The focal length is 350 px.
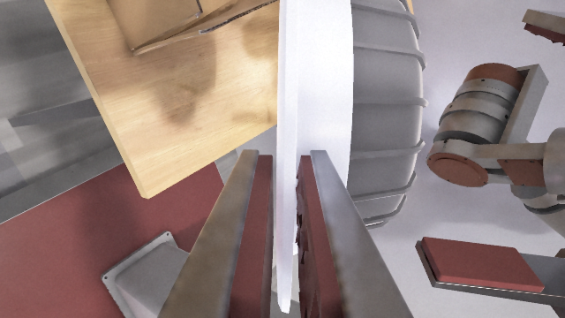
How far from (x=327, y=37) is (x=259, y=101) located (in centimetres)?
35.8

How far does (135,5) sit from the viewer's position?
10.96 inches

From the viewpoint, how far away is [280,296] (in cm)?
7.9

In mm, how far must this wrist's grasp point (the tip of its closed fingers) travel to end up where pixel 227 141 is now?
326

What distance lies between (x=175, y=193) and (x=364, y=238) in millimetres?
891

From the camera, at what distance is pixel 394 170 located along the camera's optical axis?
0.281 ft

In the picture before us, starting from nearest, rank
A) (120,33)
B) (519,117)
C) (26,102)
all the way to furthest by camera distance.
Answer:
(120,33), (519,117), (26,102)

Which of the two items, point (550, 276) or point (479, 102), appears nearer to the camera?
point (550, 276)

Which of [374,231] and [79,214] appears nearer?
[79,214]

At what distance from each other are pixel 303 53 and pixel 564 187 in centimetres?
33.8

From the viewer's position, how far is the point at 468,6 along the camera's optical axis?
0.65 meters

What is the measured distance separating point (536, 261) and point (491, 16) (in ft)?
2.05

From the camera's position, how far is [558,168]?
0.991ft

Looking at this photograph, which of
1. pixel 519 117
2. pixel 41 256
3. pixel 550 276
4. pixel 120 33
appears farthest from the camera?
pixel 41 256

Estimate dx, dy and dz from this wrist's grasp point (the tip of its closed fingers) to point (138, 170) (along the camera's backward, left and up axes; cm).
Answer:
(-24.8, 13.6, -0.1)

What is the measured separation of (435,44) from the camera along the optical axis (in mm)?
713

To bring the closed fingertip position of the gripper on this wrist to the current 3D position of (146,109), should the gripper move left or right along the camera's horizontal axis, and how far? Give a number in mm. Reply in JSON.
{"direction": "left", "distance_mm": 129}

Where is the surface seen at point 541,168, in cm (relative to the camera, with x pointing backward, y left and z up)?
(-33.2, -24.8, -0.9)

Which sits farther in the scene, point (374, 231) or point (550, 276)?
point (374, 231)

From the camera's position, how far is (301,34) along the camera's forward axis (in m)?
0.07

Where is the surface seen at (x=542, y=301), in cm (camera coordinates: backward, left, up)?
(-13.8, -10.3, -5.7)

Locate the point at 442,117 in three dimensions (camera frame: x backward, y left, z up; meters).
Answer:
(-0.443, -0.205, 0.052)

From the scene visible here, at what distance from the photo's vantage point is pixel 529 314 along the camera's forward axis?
863 millimetres

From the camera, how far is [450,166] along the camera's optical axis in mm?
412

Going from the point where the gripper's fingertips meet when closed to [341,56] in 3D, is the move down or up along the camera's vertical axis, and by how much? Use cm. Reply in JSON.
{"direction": "up", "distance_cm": 3.1}

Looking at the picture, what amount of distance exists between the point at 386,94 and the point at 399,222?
993 mm

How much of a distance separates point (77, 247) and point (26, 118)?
285mm
